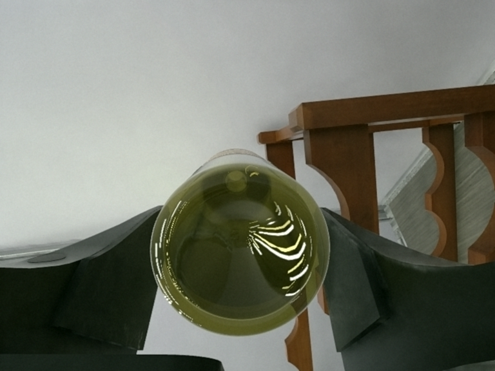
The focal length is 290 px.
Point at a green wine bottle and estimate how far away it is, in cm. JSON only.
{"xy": [223, 266], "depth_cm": 12.7}
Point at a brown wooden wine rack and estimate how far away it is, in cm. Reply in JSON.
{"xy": [322, 122], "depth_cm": 16.9}
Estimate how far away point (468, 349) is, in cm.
5.0
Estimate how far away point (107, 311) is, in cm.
8.6
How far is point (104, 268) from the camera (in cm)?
8.3
